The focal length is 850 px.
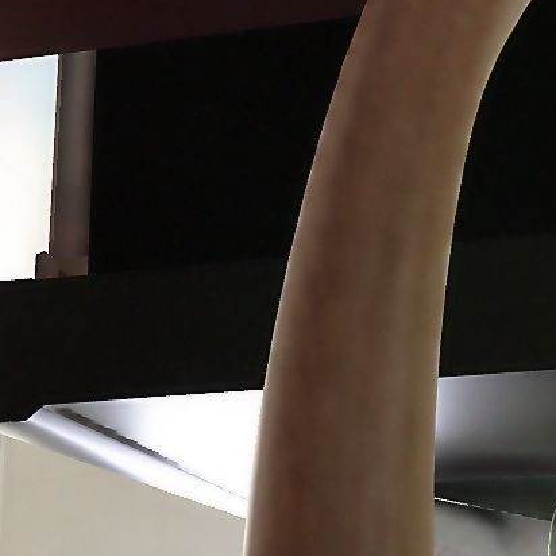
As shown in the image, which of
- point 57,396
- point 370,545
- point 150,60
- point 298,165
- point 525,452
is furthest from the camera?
point 525,452

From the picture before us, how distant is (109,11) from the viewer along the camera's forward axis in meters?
0.225

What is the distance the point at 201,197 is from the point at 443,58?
0.681 ft

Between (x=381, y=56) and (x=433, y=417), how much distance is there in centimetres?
3.4

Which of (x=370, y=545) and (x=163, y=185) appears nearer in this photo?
(x=370, y=545)

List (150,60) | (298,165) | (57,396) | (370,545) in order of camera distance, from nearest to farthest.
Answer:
(370,545)
(57,396)
(298,165)
(150,60)

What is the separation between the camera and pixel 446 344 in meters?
0.215

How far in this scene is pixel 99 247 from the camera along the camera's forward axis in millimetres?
285

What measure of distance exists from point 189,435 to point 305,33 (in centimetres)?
14.2

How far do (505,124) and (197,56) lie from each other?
4.24 inches

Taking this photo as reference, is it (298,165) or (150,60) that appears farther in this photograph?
(150,60)

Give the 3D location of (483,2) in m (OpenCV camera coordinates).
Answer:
(0.020, -0.026, 0.084)

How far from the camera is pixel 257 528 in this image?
6.6 centimetres

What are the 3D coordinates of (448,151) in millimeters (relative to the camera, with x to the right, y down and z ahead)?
(15, -11, 78)

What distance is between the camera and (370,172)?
0.075 metres

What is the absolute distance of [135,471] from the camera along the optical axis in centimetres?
32.3

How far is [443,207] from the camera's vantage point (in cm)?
7.6

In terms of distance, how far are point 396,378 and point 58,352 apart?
0.181 m

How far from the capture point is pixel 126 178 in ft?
0.957

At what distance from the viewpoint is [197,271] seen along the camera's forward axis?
0.235 metres

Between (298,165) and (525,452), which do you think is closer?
(298,165)

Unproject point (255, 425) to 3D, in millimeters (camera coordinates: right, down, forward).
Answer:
(-7, 48, 275)

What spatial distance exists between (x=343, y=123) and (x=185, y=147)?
218 millimetres
